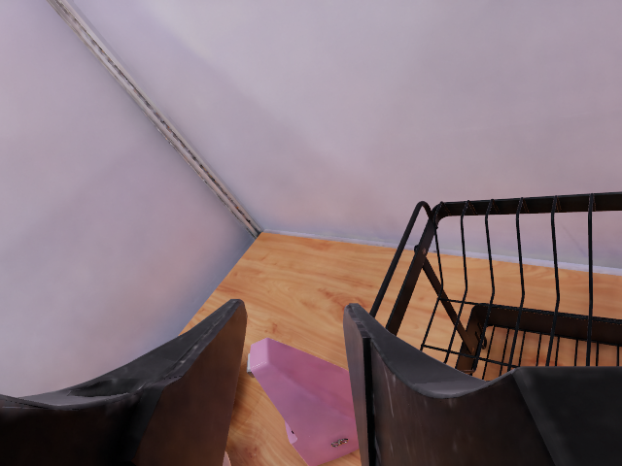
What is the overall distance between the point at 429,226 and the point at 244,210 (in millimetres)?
751

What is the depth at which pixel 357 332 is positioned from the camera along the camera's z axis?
0.110 m

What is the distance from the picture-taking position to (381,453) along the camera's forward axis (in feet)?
0.300

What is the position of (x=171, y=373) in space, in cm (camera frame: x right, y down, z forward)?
(-3.1, 3.1, 7.7)

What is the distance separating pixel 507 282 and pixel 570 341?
113 mm

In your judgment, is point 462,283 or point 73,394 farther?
point 462,283

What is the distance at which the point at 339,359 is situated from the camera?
57.7 centimetres

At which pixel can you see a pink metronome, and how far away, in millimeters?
(313,392), 410 millimeters

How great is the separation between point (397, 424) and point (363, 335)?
30mm

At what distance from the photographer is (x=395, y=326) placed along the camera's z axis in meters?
0.280

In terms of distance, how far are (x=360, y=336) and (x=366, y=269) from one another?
1.960 feet

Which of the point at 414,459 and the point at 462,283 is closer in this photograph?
the point at 414,459

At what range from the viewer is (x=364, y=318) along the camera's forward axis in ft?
0.389

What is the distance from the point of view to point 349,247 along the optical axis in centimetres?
76.8

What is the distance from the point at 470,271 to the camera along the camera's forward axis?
1.860 ft

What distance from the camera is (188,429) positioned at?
0.079 metres

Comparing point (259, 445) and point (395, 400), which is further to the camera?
point (259, 445)

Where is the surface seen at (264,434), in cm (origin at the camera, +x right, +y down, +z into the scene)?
(-7.3, 32.0, 55.1)
